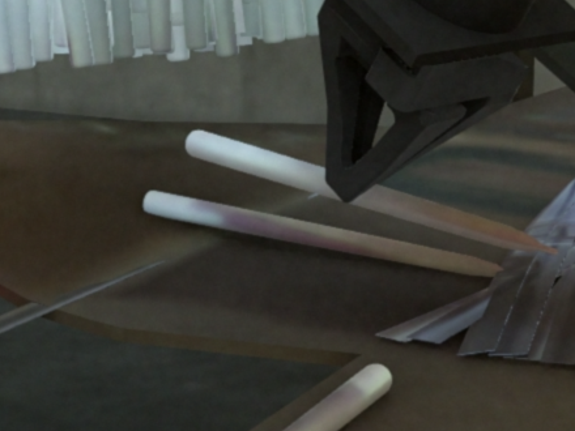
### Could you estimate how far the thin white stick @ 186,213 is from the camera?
873 mm

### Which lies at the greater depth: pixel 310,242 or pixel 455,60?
pixel 310,242

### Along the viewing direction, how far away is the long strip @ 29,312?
757 mm

